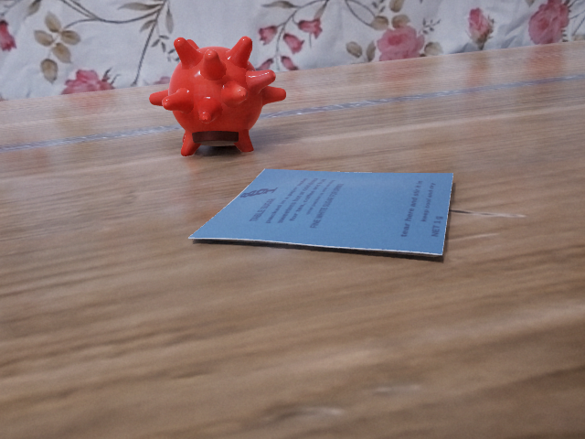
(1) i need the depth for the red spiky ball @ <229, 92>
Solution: about 22.9 cm
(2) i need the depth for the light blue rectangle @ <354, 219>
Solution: about 15.2 cm
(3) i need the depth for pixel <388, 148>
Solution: about 23.8 cm
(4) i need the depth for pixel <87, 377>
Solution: about 9.9 cm
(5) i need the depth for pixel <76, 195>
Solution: about 20.9 cm
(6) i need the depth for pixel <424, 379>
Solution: about 9.1 cm
